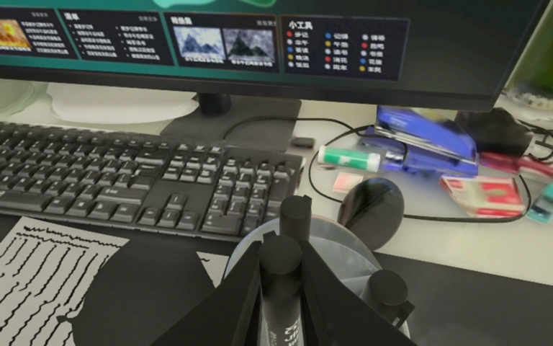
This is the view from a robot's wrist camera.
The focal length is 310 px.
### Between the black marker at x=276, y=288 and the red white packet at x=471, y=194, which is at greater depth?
The red white packet, by depth.

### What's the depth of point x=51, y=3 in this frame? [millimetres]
It's about 286 mm away.

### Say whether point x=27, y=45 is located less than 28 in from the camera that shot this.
Yes

